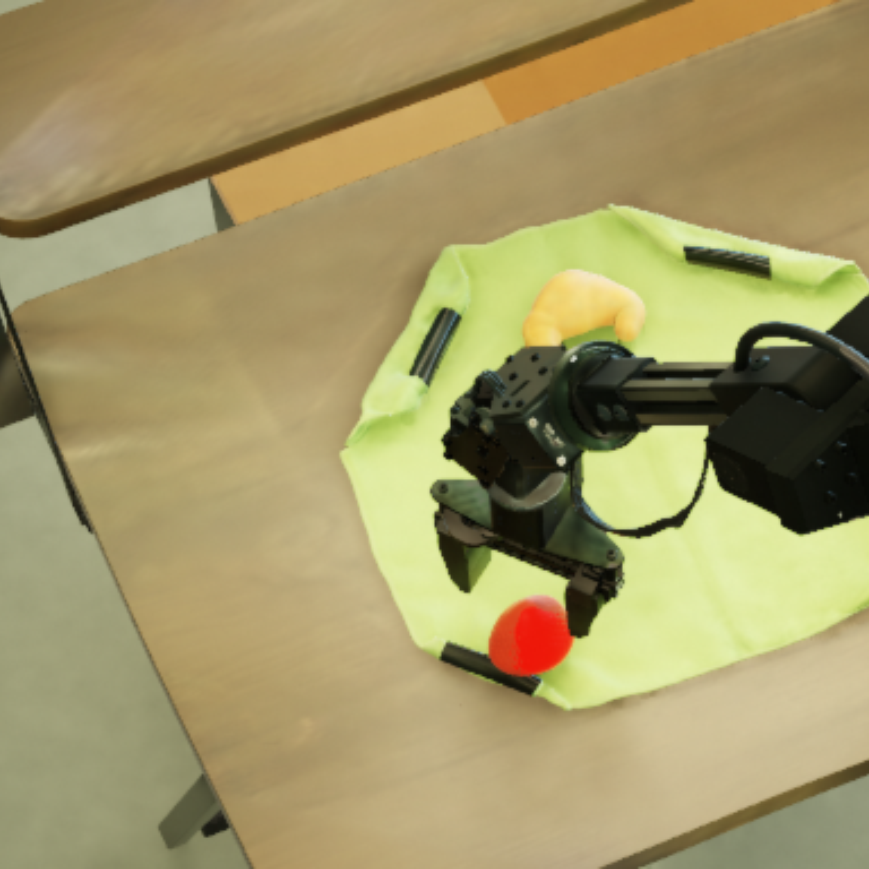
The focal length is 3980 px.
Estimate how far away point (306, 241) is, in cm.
214.1
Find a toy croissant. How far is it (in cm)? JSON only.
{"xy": [548, 315], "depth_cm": 208.0}
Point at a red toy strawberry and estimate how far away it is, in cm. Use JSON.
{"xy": [530, 630], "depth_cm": 194.8}
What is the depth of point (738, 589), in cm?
200.4
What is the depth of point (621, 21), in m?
2.065
